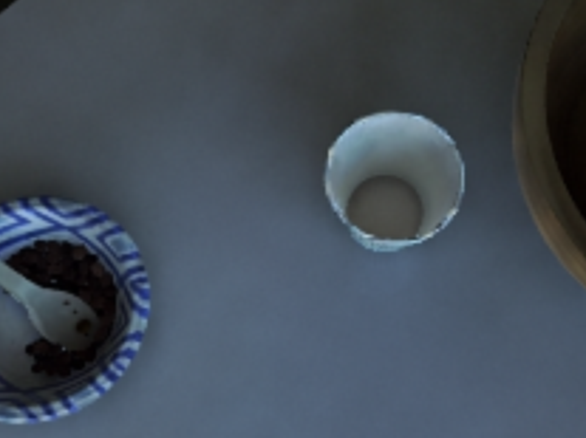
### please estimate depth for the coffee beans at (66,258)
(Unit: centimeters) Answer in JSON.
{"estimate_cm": 68.6}

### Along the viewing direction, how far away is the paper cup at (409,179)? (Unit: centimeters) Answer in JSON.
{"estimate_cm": 69.0}

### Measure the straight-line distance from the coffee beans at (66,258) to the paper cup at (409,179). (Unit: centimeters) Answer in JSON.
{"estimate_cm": 25.3}

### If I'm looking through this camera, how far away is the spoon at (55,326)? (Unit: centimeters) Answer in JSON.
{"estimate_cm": 67.9}

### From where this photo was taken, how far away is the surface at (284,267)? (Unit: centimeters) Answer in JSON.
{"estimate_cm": 69.2}

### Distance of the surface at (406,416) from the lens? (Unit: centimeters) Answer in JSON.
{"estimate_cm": 66.6}

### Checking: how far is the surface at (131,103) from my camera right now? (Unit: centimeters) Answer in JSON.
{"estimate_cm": 72.2}

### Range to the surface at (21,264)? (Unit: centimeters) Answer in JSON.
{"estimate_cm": 69.1}

